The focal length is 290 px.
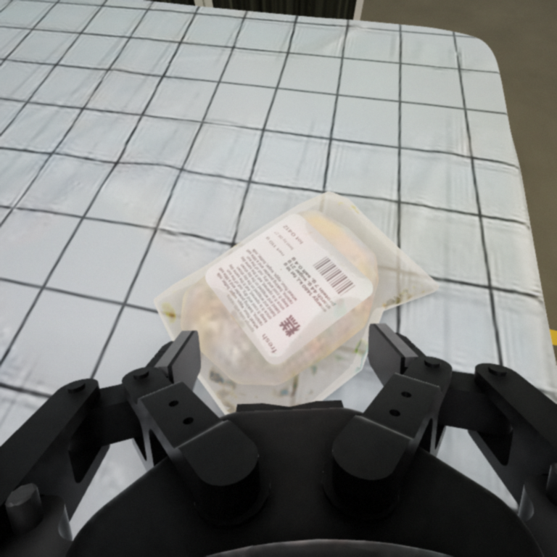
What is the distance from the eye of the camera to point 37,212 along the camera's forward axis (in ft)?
0.707

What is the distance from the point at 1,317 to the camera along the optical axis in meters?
0.181

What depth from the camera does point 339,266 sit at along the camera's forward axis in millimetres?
158

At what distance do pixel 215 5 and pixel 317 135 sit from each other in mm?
830

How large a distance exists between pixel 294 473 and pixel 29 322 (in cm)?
19.6

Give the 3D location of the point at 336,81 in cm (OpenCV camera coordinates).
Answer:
(5.5, -18.6, 27.6)

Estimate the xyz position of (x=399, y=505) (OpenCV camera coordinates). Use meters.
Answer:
(0.023, 0.042, 0.055)

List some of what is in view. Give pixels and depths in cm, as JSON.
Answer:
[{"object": "clear food bag", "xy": [302, 326], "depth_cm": 14.4}]

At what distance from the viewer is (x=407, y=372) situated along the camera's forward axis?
97 millimetres

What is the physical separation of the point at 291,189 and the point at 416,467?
19.2cm

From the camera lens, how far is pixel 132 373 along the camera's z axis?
0.102 m

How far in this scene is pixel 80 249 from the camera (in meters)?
0.201

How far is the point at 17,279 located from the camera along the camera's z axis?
192mm

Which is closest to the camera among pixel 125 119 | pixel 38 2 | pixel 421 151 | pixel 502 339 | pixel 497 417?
pixel 497 417

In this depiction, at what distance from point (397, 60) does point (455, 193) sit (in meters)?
0.169

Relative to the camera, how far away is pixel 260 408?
8.4cm

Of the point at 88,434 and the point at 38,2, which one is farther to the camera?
the point at 38,2

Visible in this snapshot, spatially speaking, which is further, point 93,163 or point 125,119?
point 125,119
